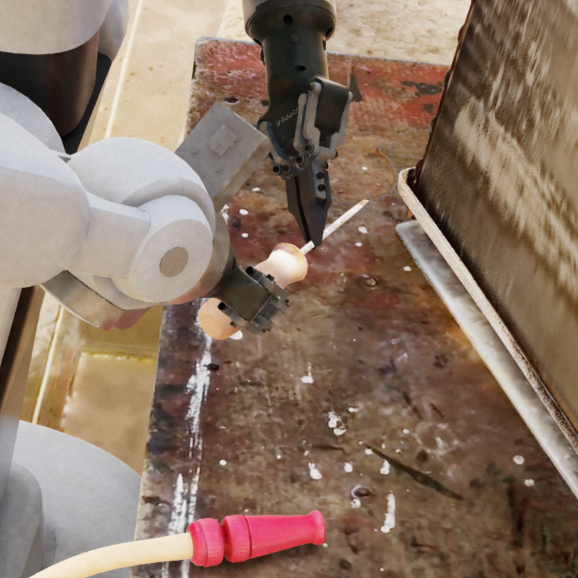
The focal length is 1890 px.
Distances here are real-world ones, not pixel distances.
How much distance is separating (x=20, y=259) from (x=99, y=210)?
5.3 cm

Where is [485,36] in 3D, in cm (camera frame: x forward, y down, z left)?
(145.5, -19.4, -15.1)

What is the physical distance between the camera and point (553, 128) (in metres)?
1.388

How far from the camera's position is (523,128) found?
1426 mm

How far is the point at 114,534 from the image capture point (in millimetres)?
1967

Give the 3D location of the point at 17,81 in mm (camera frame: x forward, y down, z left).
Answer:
(1399, -153, 201)

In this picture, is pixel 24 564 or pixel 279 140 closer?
pixel 279 140

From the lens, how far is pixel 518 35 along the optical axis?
1.412 meters

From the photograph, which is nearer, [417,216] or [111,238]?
[111,238]

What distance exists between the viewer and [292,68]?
146.2cm

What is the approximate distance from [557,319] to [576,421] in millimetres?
79

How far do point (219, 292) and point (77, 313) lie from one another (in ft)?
0.630

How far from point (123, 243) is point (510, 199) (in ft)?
1.679

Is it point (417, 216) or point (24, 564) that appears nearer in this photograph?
point (417, 216)

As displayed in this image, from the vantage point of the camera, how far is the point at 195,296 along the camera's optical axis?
3.823 feet

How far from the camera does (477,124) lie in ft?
4.875

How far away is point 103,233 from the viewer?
39.76 inches
